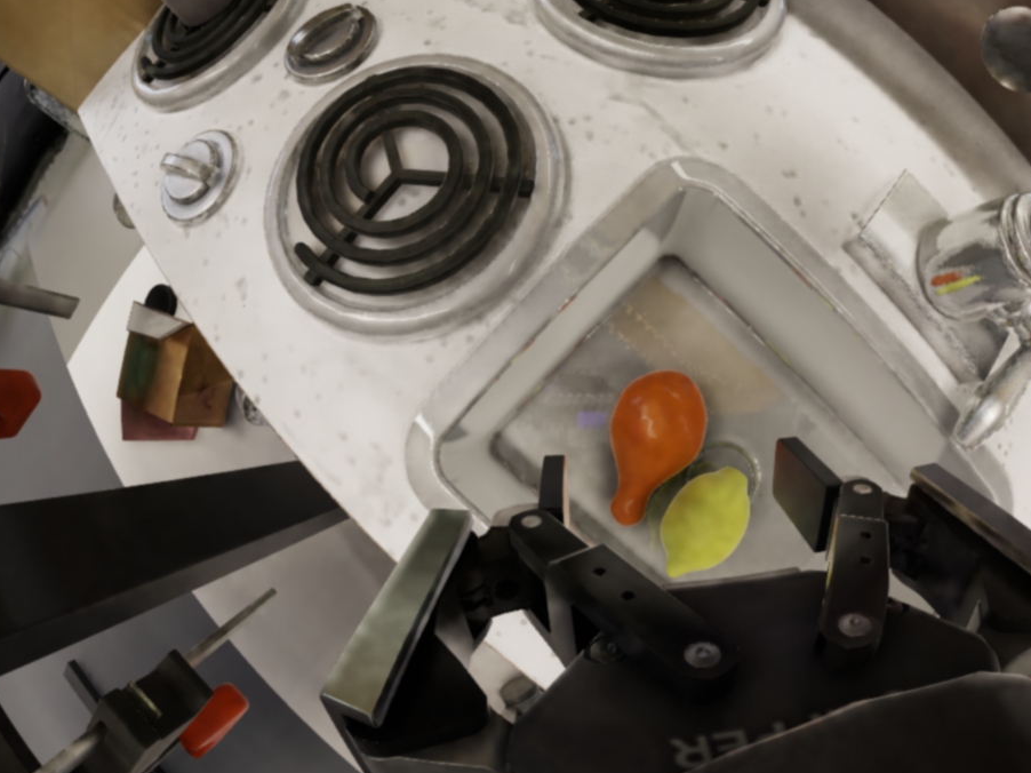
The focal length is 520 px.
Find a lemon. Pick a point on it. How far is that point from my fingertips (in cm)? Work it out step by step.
Where the fingertips would meet: at (669, 460), depth ≈ 16.9 cm
Lemon: at (712, 523), depth ≈ 22.2 cm
Ahead = object depth - fingertip depth = 22.2 - 16.9 = 5.3 cm
Right of the fingertips ≈ 2.9 cm
Down from the fingertips ≈ 3.8 cm
Straight-line distance = √(ahead² + right² + down²) = √(5.3² + 2.9² + 3.8²) = 7.1 cm
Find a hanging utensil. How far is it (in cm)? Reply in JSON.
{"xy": [1007, 38], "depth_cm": 13.3}
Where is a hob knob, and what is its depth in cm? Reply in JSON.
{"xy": [334, 37], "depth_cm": 19.2}
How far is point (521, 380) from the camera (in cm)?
22.6
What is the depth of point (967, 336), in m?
0.19
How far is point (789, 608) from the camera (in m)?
0.08
